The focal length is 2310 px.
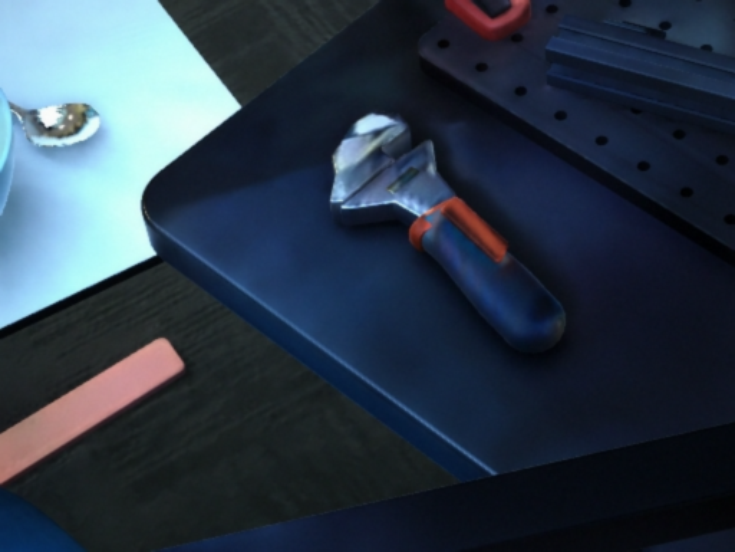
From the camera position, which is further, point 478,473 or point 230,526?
point 230,526

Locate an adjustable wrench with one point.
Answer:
(457, 236)

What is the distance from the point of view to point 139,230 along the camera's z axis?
4.160ft

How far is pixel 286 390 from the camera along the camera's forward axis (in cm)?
197.0

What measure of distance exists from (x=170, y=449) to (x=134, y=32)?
25.40 inches

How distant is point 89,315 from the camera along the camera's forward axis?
2.046 meters

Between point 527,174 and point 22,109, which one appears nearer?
point 527,174

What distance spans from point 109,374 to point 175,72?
68.9cm

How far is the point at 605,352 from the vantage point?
3.319 ft

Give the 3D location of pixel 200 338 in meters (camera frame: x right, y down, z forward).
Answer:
(-0.146, 0.054, 2.016)

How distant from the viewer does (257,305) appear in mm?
1052

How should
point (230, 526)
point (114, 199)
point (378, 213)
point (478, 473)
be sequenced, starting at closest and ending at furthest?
point (478, 473), point (378, 213), point (114, 199), point (230, 526)

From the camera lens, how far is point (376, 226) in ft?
3.518

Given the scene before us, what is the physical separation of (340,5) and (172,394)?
48.1cm

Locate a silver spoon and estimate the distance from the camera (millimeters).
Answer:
(79, 127), 1312 millimeters

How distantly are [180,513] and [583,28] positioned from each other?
0.911 metres

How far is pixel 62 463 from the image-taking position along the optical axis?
76.64 inches

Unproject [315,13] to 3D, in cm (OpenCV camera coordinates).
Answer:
(-5.1, -25.5, 225.6)

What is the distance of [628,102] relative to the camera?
108.1 cm
